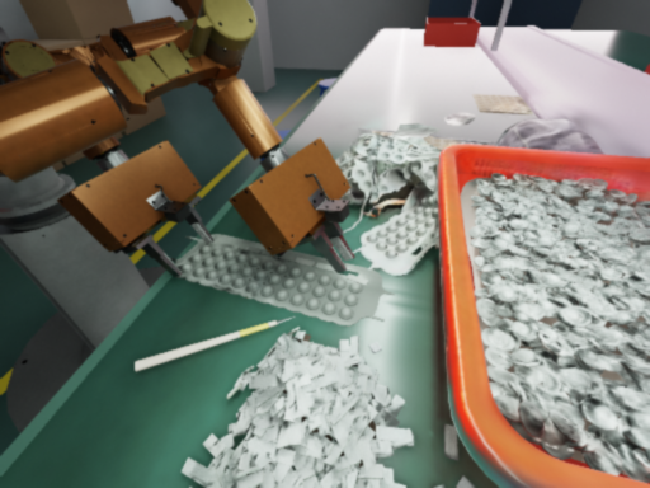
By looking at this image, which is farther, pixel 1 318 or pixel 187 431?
pixel 1 318

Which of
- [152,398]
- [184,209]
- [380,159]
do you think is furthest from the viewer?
[380,159]

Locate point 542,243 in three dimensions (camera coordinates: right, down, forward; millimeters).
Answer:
(248, -1, 349)

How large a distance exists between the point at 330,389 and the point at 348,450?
0.054 m

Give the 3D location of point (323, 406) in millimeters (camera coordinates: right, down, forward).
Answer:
(-2, 153, 289)

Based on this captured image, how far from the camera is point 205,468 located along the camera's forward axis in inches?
10.65

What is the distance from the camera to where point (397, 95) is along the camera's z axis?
45.97 inches

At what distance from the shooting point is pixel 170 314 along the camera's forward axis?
16.11 inches

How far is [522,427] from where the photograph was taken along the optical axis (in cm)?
19.4

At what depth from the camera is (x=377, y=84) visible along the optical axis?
1.302 metres

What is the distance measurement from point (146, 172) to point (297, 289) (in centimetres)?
26.3

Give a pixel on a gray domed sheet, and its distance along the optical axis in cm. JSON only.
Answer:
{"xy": [386, 248], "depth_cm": 49.7}

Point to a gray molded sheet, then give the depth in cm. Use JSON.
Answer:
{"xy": [230, 268], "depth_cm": 46.4}

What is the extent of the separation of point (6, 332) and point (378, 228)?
1.629m

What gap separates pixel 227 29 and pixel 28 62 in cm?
25.7

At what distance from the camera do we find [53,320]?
34.78 inches

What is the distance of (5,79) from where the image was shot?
355mm

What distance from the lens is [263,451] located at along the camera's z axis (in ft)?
0.897
